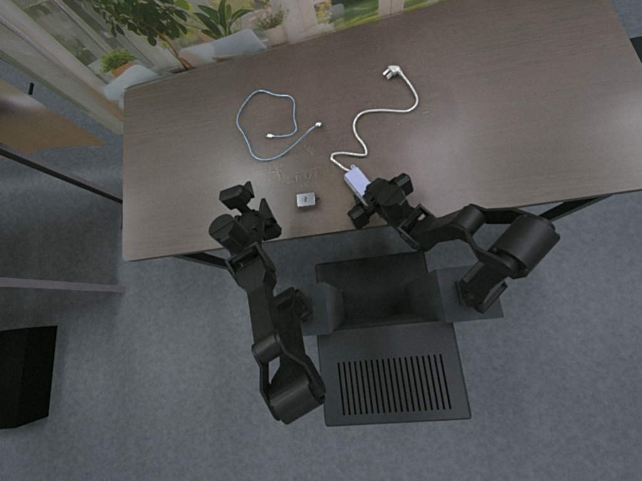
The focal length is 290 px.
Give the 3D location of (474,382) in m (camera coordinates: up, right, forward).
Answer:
(-0.663, 0.718, 1.343)

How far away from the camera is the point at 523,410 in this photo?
1.291 m

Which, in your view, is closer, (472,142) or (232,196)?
(232,196)

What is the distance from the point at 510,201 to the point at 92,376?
7.202 feet

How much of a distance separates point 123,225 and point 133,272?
957 mm

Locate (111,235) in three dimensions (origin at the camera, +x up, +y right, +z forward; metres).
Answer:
(0.034, -1.327, 1.820)

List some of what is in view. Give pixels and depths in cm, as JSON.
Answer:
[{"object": "light blue usb charging cable", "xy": [270, 136], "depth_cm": 92.6}]

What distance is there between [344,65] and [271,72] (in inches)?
9.91

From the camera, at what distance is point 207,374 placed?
5.059 ft

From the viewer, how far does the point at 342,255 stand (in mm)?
1565

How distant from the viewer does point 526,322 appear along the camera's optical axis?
1362 millimetres

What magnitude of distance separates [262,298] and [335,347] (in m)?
0.426

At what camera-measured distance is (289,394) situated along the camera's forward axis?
0.421m

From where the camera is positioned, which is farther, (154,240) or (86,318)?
(86,318)

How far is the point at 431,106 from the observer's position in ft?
2.854

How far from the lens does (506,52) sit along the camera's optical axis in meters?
0.869

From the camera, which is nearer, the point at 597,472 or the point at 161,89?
the point at 161,89

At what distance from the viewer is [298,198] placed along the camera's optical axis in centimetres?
84.4
